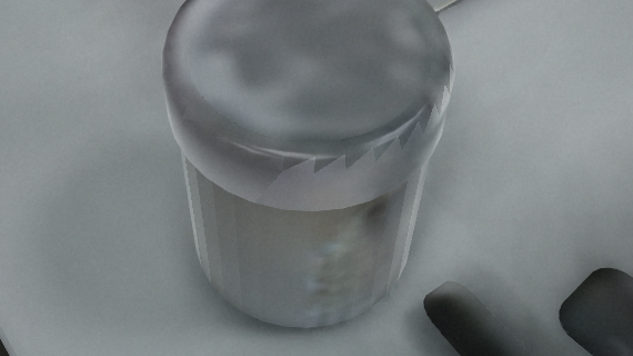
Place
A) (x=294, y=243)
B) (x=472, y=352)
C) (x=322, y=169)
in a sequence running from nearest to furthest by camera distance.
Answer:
(x=322, y=169) < (x=294, y=243) < (x=472, y=352)

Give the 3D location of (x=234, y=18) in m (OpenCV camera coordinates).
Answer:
(-0.017, -0.034, 0.187)

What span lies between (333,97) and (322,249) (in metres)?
0.036

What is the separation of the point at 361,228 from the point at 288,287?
0.089 feet

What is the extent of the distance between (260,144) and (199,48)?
29 mm

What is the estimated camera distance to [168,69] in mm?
178

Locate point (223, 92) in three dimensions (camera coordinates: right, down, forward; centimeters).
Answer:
(-1.8, -1.7, 17.5)

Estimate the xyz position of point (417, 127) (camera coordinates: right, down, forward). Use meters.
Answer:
(0.020, -0.010, 0.171)

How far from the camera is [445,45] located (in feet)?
0.602

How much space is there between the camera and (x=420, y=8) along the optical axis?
189 mm

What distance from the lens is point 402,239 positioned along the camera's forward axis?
0.211 meters

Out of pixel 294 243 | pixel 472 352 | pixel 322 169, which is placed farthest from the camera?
pixel 472 352

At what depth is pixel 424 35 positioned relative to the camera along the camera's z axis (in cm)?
18.7

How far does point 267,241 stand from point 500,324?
6.6 centimetres

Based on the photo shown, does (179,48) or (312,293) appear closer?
(179,48)

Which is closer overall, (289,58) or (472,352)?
(289,58)

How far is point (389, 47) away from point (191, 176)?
5.2cm

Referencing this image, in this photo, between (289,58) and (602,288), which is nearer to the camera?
(289,58)

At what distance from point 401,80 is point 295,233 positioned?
1.53 inches

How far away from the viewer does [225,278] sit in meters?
0.216

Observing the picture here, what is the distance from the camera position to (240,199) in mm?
183

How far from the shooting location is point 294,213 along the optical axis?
0.181 metres

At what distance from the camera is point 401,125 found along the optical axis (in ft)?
0.558
